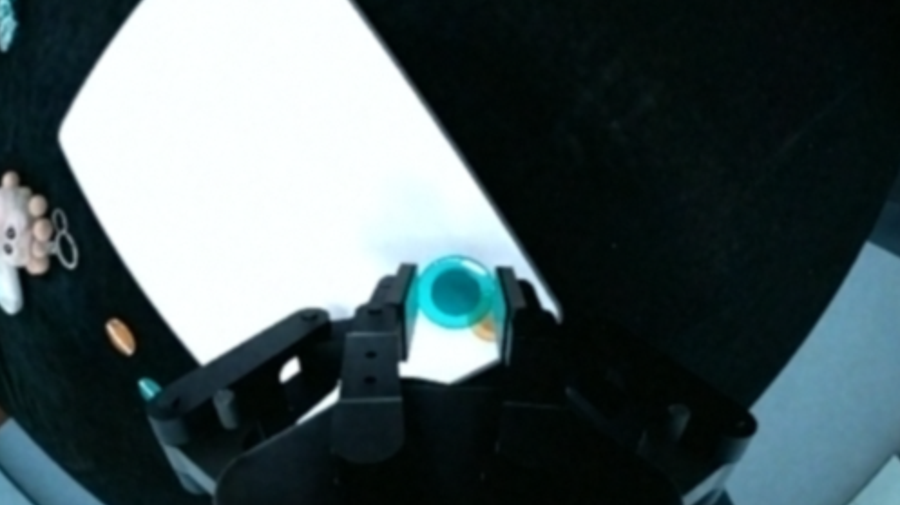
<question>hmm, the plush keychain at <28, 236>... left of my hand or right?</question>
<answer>left</answer>
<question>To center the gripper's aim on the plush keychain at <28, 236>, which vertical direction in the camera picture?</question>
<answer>up</answer>
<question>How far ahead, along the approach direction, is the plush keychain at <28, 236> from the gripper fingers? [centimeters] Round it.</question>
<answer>4</answer>
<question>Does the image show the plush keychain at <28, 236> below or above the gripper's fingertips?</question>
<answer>above</answer>
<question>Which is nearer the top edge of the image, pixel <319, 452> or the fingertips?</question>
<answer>the fingertips</answer>
